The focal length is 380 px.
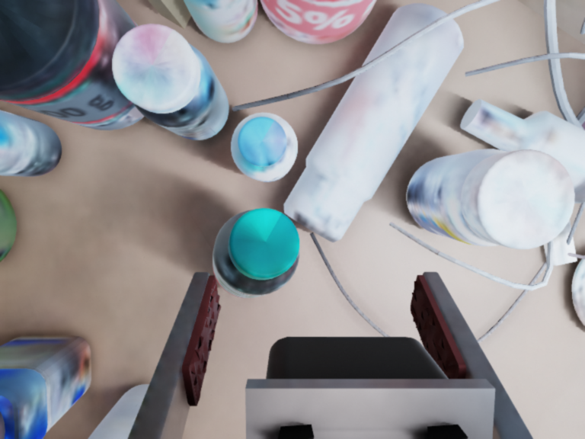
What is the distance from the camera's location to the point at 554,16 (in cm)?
24.9

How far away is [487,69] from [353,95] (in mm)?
82

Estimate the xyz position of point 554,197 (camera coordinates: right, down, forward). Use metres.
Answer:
(0.134, -0.012, 0.197)

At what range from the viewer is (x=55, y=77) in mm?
177

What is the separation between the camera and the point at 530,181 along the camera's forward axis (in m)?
0.196

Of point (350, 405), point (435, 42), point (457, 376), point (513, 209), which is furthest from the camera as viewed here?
point (435, 42)

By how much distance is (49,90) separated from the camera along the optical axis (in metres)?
0.184

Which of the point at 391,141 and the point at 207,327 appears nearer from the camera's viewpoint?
the point at 207,327

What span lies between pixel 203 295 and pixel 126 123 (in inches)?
7.87

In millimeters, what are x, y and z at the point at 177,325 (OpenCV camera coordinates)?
(-34, 31, 114)

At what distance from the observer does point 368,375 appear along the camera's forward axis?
4.7 cm

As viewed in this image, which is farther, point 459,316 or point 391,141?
point 391,141

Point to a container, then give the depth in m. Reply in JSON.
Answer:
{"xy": [75, 375], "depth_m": 0.280}

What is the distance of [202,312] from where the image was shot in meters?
0.119

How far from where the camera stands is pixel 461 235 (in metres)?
0.230

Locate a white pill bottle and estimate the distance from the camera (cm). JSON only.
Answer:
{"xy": [424, 198], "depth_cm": 25.7}

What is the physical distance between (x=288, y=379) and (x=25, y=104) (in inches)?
8.49

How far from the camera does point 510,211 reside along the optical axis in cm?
19.7

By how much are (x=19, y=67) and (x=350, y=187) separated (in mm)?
183
